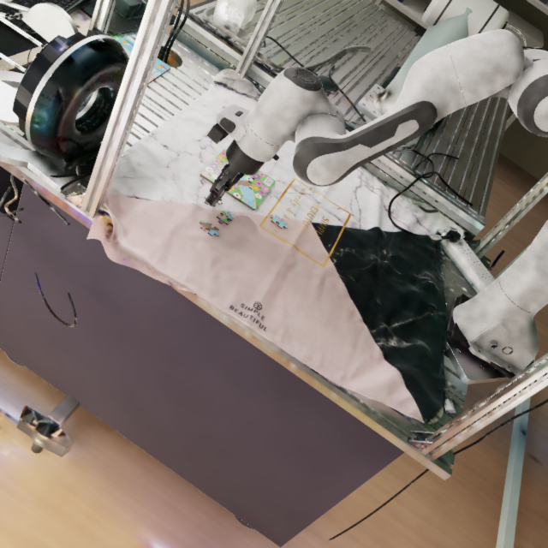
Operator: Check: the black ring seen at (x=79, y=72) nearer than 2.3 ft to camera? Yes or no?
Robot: No
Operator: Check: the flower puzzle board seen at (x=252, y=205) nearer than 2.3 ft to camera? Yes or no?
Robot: No
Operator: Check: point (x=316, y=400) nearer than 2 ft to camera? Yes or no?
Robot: No
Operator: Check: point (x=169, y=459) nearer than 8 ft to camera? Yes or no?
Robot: Yes
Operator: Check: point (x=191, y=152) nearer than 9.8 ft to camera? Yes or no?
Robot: Yes
